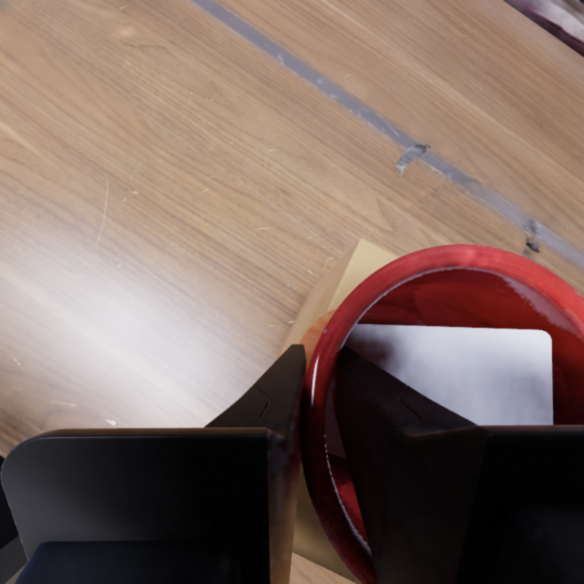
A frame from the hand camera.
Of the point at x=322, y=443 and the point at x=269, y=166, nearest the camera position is the point at x=322, y=443.
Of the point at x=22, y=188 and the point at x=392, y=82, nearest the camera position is the point at x=22, y=188.
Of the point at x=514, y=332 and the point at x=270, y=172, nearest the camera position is the point at x=514, y=332.
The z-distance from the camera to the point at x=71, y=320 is 12.0 inches.
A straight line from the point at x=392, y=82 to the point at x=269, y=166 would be 7.3 inches long.
